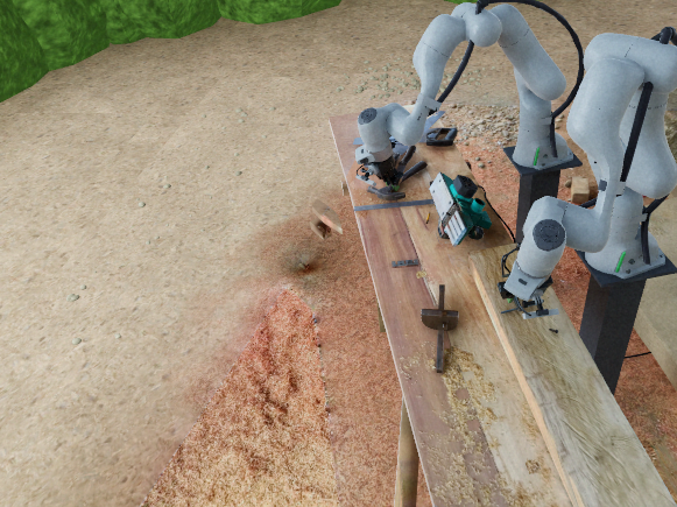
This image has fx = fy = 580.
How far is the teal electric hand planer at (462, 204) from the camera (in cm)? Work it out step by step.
Physical size ≈ 15.1 cm
Opposite edges: (437, 212), (481, 199)
Size in the image = √((481 - 437)² + (212 - 199)²) = 46 px
Depth = focal length · physical size / size in the image = 580 · 15.1 / 46 = 190.4 cm
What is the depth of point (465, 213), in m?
1.797
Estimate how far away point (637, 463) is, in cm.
117.3
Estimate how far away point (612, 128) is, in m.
1.223
